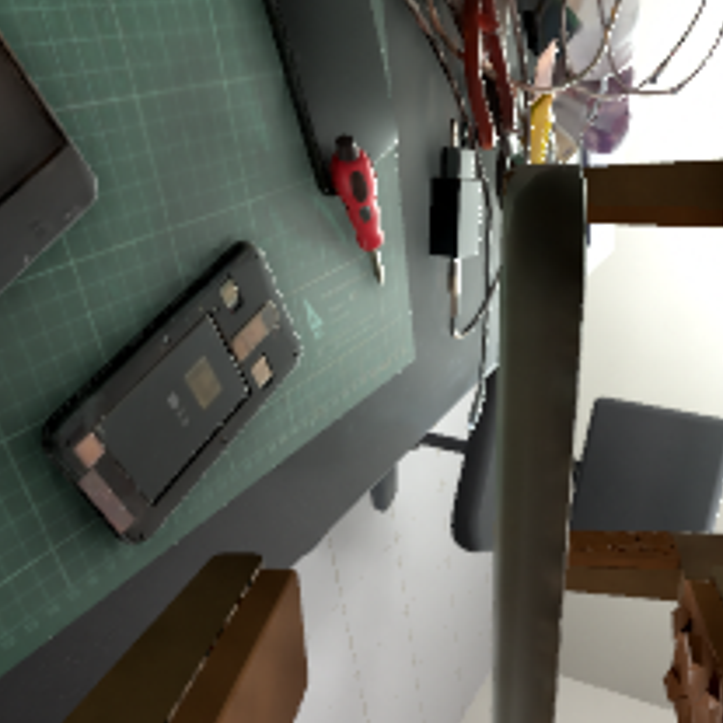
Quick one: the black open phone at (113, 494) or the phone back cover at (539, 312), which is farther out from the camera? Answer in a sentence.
Of the phone back cover at (539, 312) and the black open phone at (113, 494), the one with the larger depth is the black open phone.
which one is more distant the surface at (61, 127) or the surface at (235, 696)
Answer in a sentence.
Between the surface at (61, 127) and the surface at (235, 696), the more distant from the lens is the surface at (61, 127).
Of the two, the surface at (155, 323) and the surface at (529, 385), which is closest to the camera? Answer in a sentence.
Of the surface at (155, 323) and the surface at (529, 385), nearest the camera position is the surface at (529, 385).
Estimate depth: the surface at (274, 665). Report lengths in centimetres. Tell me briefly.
The surface at (274, 665) sits 5.6 centimetres from the camera.
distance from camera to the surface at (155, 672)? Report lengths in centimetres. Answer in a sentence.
From the lens, the surface at (155, 672) is about 5.0 centimetres away.
